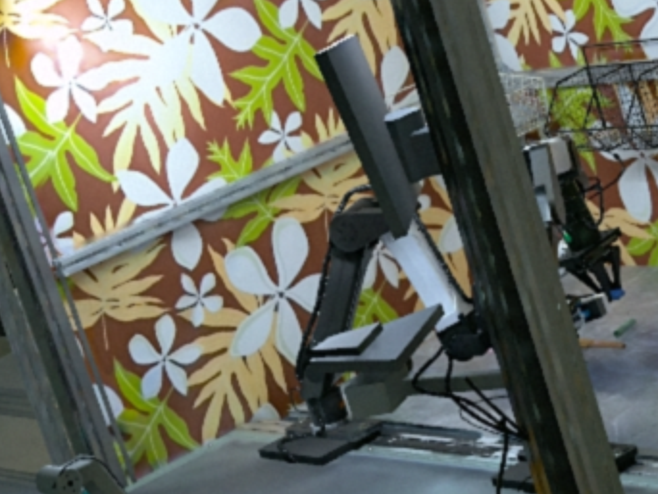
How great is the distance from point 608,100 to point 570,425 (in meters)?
1.423

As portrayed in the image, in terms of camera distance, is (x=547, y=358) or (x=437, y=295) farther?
(x=437, y=295)

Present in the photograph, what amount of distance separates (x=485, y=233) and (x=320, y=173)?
1.364 metres

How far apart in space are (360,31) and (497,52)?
0.996ft

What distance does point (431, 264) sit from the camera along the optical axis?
3.769 metres

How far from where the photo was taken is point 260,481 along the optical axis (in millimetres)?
3862

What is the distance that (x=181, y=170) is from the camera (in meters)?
4.139

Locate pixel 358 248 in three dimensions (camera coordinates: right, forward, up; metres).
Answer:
(0.047, 3.796, -0.003)

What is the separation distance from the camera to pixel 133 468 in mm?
4080

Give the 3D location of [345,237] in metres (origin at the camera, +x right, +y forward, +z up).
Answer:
(0.026, 3.787, 0.015)

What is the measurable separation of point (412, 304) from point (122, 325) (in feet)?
2.090

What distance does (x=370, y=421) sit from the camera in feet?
12.839

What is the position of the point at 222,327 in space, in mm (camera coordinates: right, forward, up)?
(-188, 4193, -142)

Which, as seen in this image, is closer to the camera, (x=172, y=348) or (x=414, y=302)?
(x=172, y=348)

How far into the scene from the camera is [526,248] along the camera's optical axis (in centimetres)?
294.5

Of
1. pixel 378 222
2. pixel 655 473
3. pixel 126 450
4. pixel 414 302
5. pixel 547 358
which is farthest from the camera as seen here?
pixel 414 302

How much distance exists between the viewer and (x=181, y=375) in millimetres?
4142

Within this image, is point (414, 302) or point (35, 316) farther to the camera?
point (414, 302)

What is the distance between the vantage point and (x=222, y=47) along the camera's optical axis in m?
4.191

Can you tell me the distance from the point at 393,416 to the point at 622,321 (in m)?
0.442

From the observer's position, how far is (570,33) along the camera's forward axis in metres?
4.354

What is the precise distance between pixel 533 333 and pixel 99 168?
1.255m

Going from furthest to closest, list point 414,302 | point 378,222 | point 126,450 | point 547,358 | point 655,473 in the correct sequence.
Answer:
point 414,302 → point 126,450 → point 378,222 → point 655,473 → point 547,358
